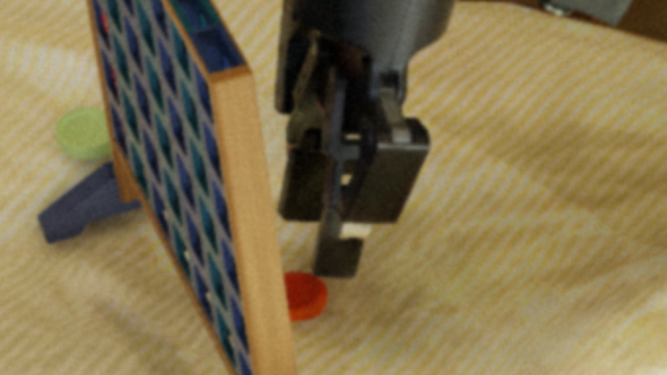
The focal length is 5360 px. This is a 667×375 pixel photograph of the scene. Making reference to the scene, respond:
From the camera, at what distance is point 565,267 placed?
8.319 feet

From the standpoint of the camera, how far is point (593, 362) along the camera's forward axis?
94.72 inches

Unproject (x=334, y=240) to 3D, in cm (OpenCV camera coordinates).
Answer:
(0.0, 2.5, 249.9)

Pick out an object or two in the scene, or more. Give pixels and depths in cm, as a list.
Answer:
- blue gameboard [159,93]: 243.8 cm

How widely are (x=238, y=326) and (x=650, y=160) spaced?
0.287 metres

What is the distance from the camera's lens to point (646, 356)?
7.897ft

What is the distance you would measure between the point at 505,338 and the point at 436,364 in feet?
0.113

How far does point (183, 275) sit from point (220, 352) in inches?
2.32

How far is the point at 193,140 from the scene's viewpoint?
236.5 centimetres

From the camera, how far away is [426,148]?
7.988 feet

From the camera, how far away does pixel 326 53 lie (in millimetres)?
2485

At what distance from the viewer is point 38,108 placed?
267.4cm

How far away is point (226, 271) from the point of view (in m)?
2.376

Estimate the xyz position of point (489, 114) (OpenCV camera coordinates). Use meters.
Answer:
(0.077, -0.036, 2.638)
